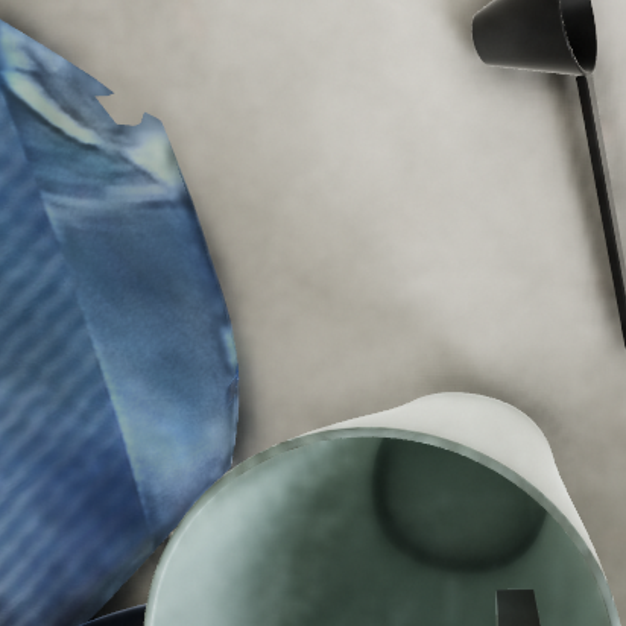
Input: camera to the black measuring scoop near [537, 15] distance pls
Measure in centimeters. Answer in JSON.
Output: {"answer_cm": 24.1}
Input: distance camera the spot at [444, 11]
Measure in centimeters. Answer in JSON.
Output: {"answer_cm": 27.4}
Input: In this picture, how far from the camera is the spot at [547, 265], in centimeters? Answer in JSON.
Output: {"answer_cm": 27.1}
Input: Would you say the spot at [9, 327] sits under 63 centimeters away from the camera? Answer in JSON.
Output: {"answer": true}
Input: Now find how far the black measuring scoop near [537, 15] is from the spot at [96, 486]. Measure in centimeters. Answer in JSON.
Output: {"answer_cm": 19.5}
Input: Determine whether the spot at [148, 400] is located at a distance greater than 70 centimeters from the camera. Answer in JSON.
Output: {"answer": false}
